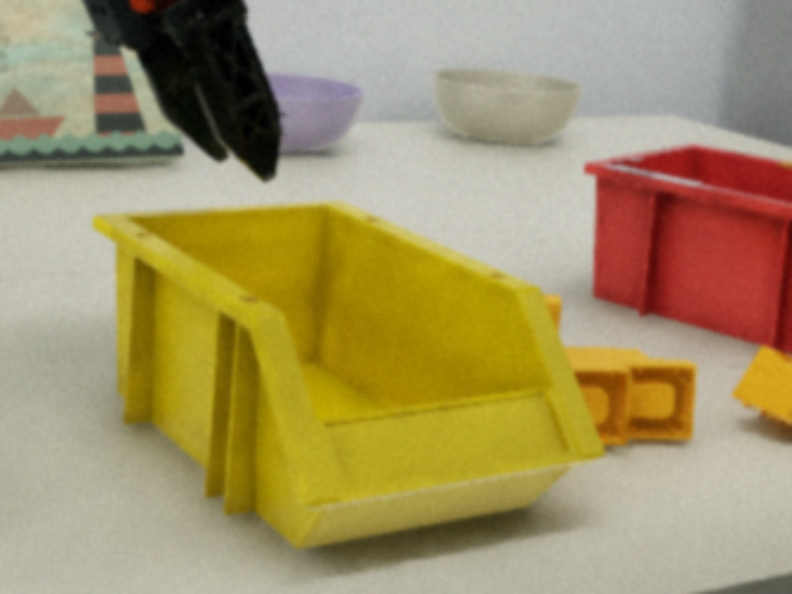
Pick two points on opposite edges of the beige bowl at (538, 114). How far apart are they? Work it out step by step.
Physical size ~ 11.9 cm
Opposite edges: (434, 101), (575, 114)
Size in the image = sqrt((575 - 434)**2 + (114 - 101)**2) = 142 px
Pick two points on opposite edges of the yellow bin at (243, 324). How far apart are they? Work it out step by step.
Physical size ~ 17.2 cm
Opposite edges: (120, 394), (555, 326)
Size in the image = sqrt((555 - 120)**2 + (394 - 326)**2) = 440 px
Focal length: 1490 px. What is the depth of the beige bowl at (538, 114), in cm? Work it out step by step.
Distance = focal length * physical size / size in the image = 1490 * 11.9 / 142 = 124.9 cm
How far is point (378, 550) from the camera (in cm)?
49.6
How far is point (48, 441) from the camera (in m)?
0.57
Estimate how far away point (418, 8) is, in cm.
136.5
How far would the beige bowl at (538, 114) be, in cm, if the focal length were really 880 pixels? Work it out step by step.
Distance = focal length * physical size / size in the image = 880 * 11.9 / 142 = 73.7 cm
